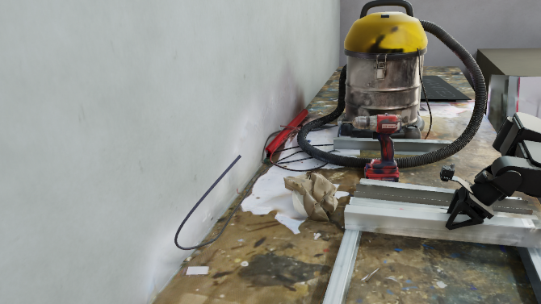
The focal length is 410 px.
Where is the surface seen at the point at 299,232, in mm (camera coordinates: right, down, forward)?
(82, 229, 1166)

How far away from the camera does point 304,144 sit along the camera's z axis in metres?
1.690

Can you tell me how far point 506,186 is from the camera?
35.07 inches

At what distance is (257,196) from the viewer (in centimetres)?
138.0

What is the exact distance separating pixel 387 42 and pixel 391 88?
182 millimetres

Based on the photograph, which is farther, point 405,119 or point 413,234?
point 405,119

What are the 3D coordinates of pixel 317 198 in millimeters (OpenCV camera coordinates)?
(140, 138, 1216)

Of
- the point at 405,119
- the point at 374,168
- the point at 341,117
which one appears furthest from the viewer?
the point at 341,117

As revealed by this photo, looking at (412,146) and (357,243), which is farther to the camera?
(412,146)

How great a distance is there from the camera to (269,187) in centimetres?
143.8

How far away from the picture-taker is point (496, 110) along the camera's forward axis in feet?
6.762

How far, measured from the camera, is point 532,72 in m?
2.339

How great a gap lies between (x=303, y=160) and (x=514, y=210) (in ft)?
2.502

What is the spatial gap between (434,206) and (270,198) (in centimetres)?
50.6

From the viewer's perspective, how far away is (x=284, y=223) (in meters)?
1.213

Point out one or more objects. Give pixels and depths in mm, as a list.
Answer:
- beige cloth rag (313, 185): 1228 mm
- yellow-topped vacuum cleaner (392, 79): 1621 mm
- white sheet (270, 182): 1473 mm
- black rectangular panel (439, 93): 2372 mm
- red cordless drill (388, 122): 1363 mm

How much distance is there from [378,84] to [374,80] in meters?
0.023

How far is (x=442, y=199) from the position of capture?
118.3 centimetres
